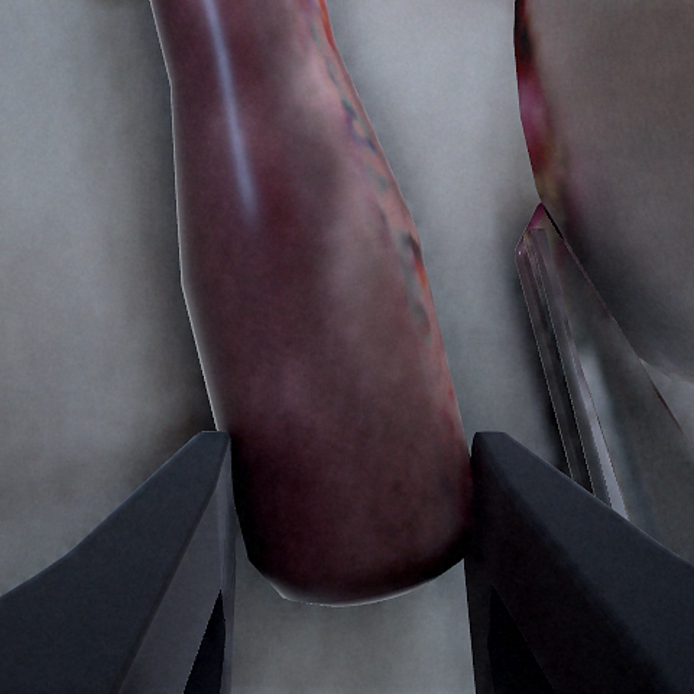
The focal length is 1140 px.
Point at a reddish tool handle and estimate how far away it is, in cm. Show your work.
Position in the image: (313, 165)
Edge pixels: (189, 318), (424, 263)
Span in pixels = √((424 − 189)² + (318 − 263)²) = 241 px
Actual span ≈ 2.1 cm
Distance = focal length × actual span ÷ span in pixels = 1140 × 2.1 ÷ 241 = 9.9 cm
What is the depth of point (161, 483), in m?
0.084
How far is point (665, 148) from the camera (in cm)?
10.4
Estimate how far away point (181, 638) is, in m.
0.070
